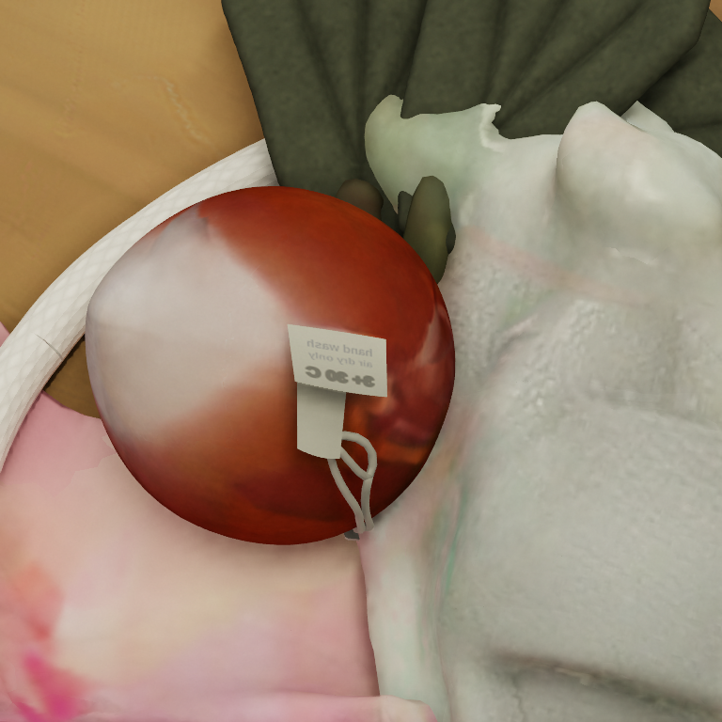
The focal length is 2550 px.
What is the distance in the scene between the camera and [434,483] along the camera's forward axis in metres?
0.54

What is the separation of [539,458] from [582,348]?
29 millimetres

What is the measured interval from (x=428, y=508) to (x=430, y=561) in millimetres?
12

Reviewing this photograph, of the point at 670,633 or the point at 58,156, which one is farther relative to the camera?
the point at 58,156

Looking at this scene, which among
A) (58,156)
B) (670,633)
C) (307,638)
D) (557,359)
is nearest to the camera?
(670,633)

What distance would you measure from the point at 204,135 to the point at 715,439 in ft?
0.55

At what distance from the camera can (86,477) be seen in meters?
0.58

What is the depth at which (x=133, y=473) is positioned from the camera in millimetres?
541

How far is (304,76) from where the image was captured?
1.904 ft

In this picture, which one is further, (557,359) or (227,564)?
(227,564)

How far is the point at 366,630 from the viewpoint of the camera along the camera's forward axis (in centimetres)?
56.4

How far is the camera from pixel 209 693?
0.54 metres

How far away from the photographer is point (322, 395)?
51.1 centimetres

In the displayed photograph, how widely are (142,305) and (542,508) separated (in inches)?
3.60

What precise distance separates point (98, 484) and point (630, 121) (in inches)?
5.70

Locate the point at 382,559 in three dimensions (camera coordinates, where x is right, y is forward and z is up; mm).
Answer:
(5, 552, -43)

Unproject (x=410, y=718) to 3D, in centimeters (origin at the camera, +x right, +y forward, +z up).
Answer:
(1.0, 52.4, -7.4)

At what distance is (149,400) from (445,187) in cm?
8.9

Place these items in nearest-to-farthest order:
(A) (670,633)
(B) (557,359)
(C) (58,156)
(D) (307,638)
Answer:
(A) (670,633) → (B) (557,359) → (D) (307,638) → (C) (58,156)

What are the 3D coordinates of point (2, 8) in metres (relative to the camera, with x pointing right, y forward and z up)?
(-0.087, 0.620, 0.086)

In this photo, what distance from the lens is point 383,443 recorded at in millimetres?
525

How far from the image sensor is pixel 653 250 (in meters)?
0.52
